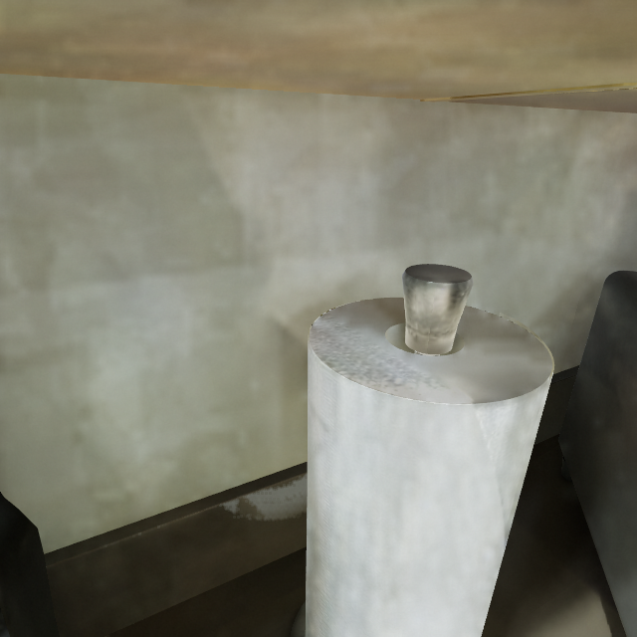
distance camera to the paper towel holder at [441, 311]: 21.8 cm
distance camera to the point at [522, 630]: 38.4 cm
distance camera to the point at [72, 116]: 24.3 cm
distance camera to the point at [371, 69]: 18.4 cm
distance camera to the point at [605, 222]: 52.3 cm
